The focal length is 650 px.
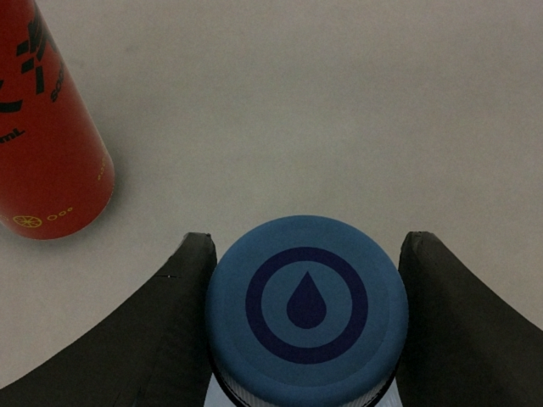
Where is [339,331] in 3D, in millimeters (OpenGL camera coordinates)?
(10, -18, -94)

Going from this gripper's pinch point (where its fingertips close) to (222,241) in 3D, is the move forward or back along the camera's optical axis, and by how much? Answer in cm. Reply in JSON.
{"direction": "forward", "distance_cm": 18.0}

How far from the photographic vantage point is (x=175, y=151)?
1.053ft

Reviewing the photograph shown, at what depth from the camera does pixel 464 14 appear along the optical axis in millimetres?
356

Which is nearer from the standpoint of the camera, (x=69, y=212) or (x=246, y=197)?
(x=69, y=212)

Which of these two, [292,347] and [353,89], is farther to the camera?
[353,89]

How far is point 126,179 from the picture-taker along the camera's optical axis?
31.4 cm

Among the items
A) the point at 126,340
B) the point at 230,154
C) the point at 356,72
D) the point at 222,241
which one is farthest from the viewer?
the point at 356,72

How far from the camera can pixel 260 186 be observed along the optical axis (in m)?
0.311

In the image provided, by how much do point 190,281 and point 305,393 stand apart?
2.3 centimetres

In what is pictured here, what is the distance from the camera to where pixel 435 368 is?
0.304 ft

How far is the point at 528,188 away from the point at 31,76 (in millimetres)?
224

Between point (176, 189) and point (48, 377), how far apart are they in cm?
24.3

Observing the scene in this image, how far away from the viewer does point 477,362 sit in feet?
0.245

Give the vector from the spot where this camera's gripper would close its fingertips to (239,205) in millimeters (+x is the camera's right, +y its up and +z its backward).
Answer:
(-21, 15, -188)

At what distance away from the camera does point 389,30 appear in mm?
352

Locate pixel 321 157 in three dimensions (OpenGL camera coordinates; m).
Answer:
(0.024, 0.023, -0.318)

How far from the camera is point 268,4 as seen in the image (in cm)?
36.2

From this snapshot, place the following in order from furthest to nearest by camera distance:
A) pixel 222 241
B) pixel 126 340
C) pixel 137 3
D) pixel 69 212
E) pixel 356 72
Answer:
pixel 137 3
pixel 356 72
pixel 222 241
pixel 69 212
pixel 126 340

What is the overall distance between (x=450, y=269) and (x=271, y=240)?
0.089ft

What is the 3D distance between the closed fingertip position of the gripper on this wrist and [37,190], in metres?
0.166

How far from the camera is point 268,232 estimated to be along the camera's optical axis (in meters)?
0.102

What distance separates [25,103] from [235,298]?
147mm

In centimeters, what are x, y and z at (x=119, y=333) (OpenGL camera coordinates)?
(-1.9, -1.6, -8.0)

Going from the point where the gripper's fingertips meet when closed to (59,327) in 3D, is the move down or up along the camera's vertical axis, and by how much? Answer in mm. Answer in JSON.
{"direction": "down", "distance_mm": 38}

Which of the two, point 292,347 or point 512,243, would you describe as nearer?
point 292,347
